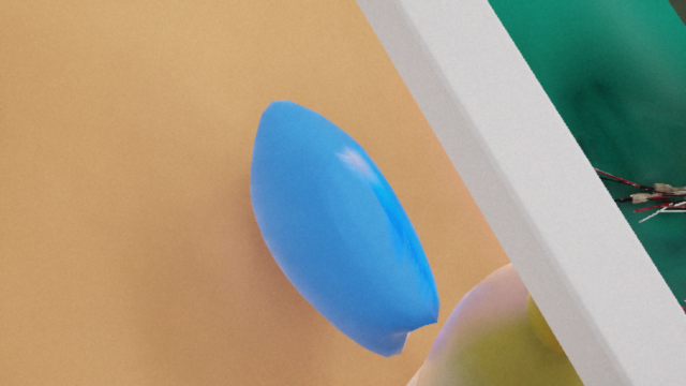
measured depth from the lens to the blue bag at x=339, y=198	21 inches
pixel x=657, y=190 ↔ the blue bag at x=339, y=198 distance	28 inches
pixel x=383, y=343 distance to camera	22 inches
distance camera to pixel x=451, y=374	18 inches
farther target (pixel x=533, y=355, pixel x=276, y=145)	Pixel x=276, y=145
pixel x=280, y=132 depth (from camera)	23 inches
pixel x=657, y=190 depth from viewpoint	47 inches
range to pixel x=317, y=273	22 inches
